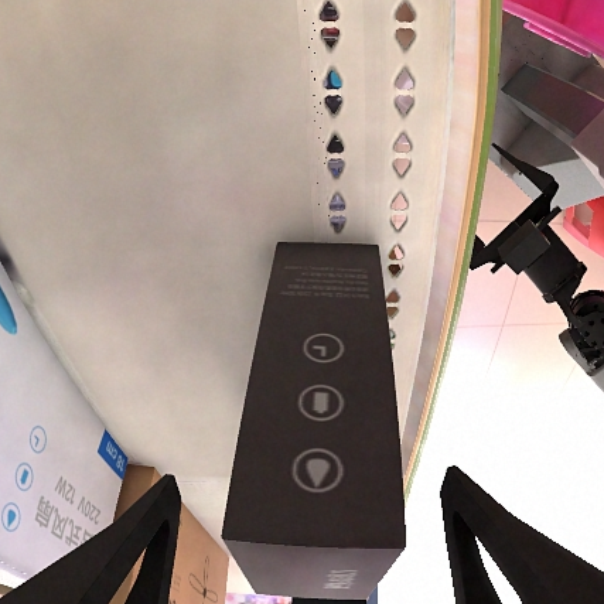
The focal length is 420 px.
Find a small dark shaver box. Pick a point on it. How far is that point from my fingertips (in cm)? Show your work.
Where the fingertips would meet: at (310, 486), depth ≈ 13.2 cm
Small dark shaver box: at (304, 517), depth ≈ 9.3 cm
Forward = object depth − fingertip depth = 9.3 − 13.2 = -3.9 cm
Right of the fingertips ≈ -0.1 cm
Down from the fingertips ≈ -0.6 cm
Distance = √(forward² + right² + down²) = √((-3.9)² + (-0.1)² + (-0.6)²) = 3.9 cm
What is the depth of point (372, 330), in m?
0.135
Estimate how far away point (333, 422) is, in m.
0.111
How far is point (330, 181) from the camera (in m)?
0.151
